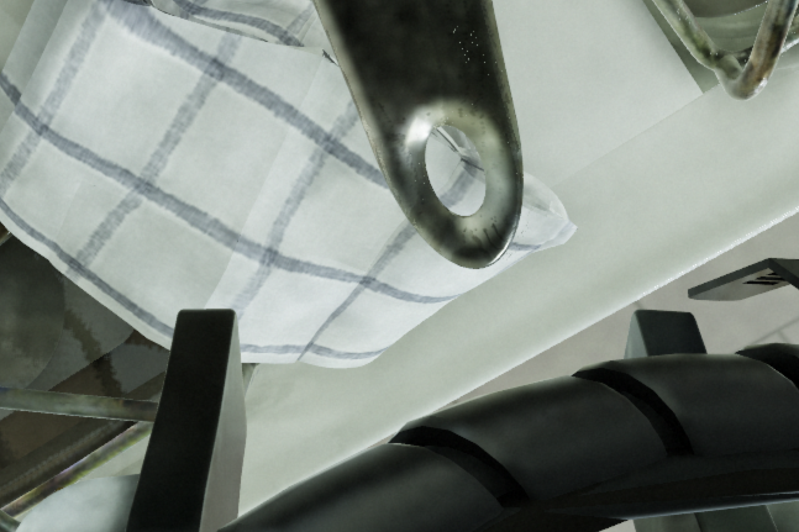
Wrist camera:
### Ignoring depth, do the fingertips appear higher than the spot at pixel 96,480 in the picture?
Yes

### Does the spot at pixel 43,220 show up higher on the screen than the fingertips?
Yes

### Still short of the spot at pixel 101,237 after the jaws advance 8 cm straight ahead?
Yes

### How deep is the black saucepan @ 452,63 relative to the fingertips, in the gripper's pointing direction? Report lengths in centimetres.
Roughly 4.1 cm

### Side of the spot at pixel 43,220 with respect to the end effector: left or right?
Left

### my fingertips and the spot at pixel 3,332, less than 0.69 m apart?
Yes

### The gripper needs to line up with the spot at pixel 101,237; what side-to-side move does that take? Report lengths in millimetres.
Left 84 mm

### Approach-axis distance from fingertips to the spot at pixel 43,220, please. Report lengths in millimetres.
Roughly 154 mm

